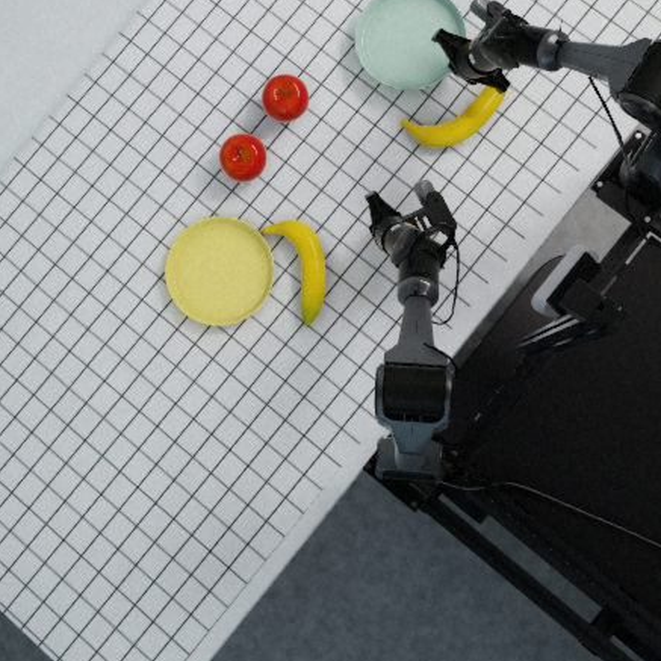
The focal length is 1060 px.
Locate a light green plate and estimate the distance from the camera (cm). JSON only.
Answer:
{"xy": [413, 67], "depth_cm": 176.8}

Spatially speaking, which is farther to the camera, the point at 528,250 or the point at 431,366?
the point at 528,250

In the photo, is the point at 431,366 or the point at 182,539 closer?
the point at 431,366

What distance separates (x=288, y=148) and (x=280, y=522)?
0.623 meters

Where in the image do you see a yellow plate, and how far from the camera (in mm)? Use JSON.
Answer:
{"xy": [217, 263], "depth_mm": 1783}

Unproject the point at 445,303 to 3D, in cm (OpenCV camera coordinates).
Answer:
(18.9, -4.6, 176.5)

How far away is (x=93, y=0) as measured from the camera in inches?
65.50

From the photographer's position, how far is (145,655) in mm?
1746

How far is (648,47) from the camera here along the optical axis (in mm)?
1346

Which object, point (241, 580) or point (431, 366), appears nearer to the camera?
point (431, 366)

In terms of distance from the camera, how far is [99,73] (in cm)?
182.1

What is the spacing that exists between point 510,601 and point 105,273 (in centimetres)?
124.5

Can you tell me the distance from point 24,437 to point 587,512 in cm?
93.3

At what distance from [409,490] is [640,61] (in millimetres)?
763

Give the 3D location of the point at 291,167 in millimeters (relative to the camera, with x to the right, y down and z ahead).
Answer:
(-67, -279, 1793)

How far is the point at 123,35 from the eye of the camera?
71.82 inches

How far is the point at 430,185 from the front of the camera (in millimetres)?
1623

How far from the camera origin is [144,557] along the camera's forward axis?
175.7 centimetres

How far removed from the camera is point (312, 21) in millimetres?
1810
